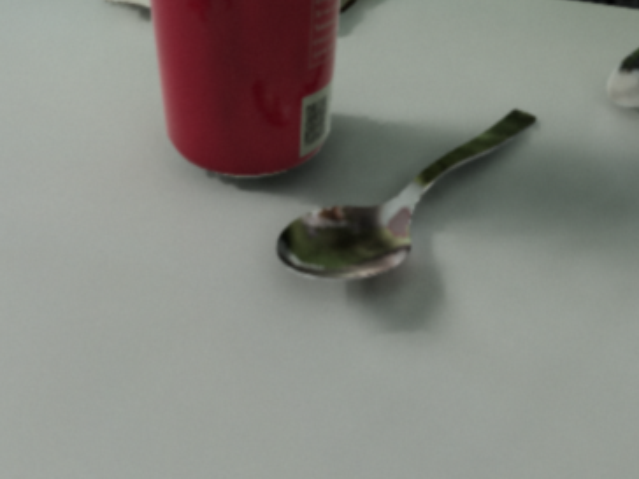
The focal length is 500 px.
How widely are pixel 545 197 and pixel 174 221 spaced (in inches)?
5.35

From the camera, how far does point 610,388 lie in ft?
0.44

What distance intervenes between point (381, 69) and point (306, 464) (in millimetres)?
210

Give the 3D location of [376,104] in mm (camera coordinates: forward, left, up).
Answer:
(236, -28, 68)

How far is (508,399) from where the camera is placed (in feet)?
0.43

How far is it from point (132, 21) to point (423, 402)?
282 mm

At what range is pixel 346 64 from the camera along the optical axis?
0.27m

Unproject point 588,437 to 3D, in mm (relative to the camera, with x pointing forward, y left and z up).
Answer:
(125, -62, -43)

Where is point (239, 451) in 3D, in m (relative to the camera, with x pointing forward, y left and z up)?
(0.118, 0.017, -0.043)

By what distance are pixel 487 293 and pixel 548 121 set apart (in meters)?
0.12

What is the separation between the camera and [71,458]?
0.378ft

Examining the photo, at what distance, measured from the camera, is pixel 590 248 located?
171 mm

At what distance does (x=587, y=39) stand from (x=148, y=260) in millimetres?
321

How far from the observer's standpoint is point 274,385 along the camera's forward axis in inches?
5.10

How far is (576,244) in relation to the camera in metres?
0.17

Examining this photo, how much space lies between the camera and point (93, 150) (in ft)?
0.64

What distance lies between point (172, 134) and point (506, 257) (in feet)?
0.40

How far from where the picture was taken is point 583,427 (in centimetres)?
12.7
